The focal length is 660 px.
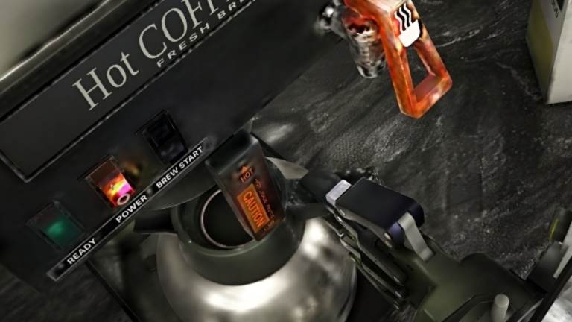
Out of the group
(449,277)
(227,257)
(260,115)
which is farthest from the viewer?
(260,115)

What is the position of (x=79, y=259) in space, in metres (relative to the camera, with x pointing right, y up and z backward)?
(-0.091, -0.044, -0.291)

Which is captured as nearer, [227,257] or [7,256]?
[7,256]

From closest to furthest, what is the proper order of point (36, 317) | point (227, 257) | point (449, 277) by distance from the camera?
point (449, 277) → point (227, 257) → point (36, 317)

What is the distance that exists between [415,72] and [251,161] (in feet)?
1.517

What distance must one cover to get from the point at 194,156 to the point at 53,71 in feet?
0.311

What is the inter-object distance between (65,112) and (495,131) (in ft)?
1.762

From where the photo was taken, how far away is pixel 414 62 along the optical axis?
0.753m

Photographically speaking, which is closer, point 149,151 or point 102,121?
point 102,121

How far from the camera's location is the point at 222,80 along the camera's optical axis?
290 mm

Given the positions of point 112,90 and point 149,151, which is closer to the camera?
point 112,90

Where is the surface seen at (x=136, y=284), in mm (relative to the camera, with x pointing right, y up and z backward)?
(-147, -122, -650)

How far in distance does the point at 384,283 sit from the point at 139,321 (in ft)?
0.853

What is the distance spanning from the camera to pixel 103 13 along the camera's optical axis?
22.5 centimetres

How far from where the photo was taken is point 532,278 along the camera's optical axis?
403mm

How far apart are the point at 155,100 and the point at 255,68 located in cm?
5.5

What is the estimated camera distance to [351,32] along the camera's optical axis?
29.2 cm

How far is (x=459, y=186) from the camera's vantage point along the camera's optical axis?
65.6 cm

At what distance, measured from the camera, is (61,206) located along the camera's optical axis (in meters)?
0.262

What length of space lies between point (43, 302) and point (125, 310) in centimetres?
11.4

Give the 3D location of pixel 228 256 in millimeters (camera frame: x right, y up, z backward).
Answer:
(-41, -67, -464)

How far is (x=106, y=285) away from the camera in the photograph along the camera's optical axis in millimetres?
633

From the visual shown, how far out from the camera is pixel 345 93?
2.453ft
